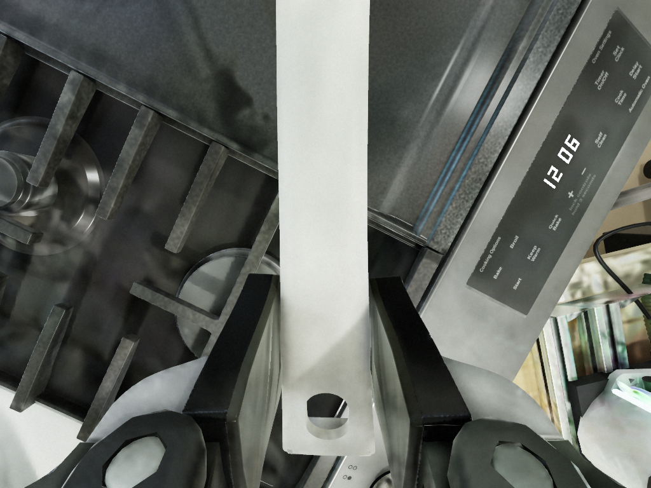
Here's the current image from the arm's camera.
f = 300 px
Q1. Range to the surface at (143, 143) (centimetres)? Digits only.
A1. 22.5

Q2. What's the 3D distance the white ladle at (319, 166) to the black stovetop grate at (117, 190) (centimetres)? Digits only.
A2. 22.8

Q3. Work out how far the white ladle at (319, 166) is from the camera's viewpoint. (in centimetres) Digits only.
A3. 5.7

